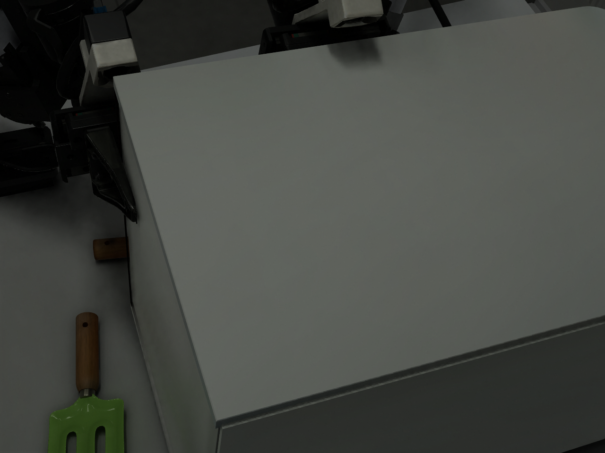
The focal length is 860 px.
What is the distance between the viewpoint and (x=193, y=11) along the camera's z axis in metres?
2.246

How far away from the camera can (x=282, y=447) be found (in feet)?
1.708

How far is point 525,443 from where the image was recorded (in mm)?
731

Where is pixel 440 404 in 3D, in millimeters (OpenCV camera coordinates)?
(88, 114, 555)

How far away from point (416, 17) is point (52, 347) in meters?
0.655

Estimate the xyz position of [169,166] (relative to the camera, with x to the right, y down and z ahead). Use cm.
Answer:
(-8.4, -3.8, 54.8)

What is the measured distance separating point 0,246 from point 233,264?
49.0 centimetres

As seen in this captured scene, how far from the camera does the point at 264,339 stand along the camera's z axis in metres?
0.487

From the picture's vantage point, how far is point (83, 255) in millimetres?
915

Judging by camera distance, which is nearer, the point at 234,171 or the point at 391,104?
the point at 234,171

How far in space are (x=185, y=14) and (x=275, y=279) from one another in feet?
6.049

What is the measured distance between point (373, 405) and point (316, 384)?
0.053 meters

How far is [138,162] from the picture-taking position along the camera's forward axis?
0.548m

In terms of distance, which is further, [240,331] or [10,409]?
[10,409]

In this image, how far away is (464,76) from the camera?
62.9cm

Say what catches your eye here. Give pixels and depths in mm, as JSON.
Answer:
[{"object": "green hand fork", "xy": [99, 412], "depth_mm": 802}]

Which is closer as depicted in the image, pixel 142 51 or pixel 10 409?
pixel 10 409

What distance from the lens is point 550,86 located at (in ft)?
2.084
